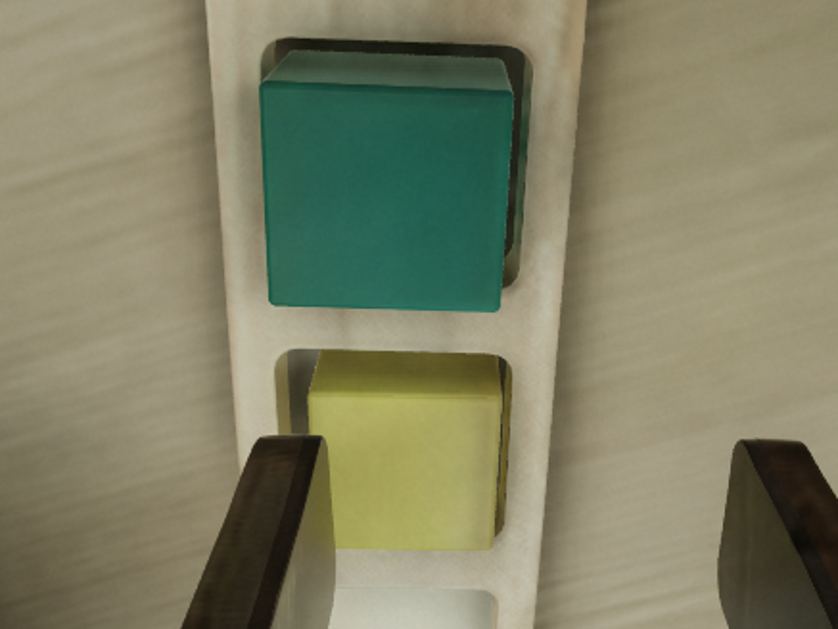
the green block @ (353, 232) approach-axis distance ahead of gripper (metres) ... 0.033
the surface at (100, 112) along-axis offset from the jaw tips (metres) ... 0.060
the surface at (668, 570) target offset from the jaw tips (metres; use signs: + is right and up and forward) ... 0.035, -0.069, 0.061
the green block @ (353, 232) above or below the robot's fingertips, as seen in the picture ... above
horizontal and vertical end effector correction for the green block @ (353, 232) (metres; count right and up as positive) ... -0.023, 0.019
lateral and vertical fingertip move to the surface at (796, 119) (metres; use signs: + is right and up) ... 0.048, 0.027
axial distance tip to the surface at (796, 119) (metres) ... 0.062
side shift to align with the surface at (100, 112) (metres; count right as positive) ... -0.067
